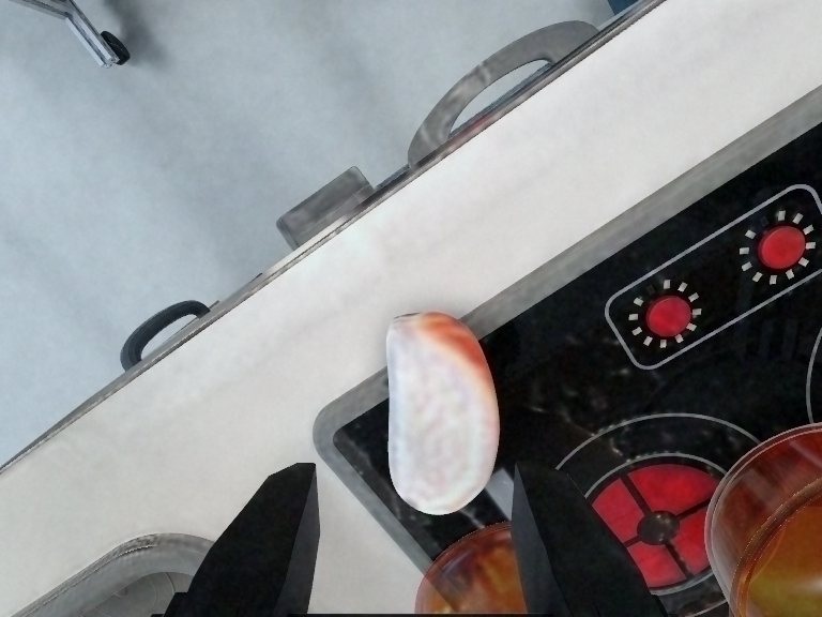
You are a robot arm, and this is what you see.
Along the approach direction, how far must the gripper still advance to reach the spot at pixel x=134, y=522? Tell me briefly.
42 mm along the approach axis.
Compute the distance along the gripper's forward axis from the finger tips to the spot at pixel x=465, y=365. Tell me briefly.
21 mm or so.
What's the along-axis gap between the gripper tips and the spot at pixel x=642, y=163? Tell me briefly.
42 mm more.
Gripper needs to face the spot at pixel x=465, y=365. What's the shift across and up/down? Tell me briefly.
Just 14 mm right and 30 mm up.
